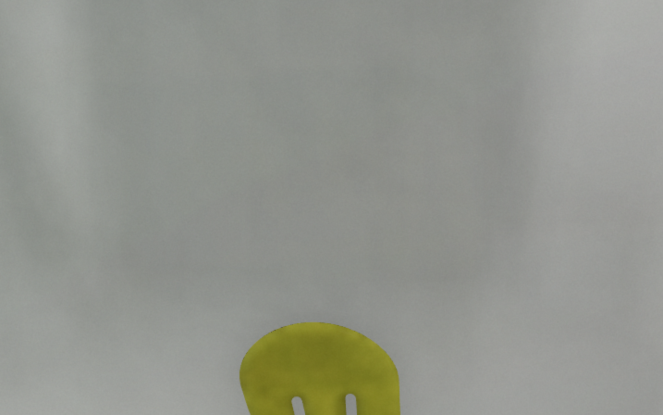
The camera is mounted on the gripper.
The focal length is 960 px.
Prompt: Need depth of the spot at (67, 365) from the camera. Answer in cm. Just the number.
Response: 14.1

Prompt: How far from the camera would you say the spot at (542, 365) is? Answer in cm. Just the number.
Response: 13.5

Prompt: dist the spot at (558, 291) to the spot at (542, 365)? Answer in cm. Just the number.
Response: 1.2

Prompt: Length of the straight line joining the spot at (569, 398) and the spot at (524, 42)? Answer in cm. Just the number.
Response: 5.2

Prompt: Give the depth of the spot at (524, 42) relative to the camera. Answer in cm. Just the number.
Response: 11.5

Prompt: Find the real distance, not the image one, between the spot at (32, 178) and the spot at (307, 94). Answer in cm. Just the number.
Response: 3.9

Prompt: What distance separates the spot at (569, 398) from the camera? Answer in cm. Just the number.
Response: 13.7

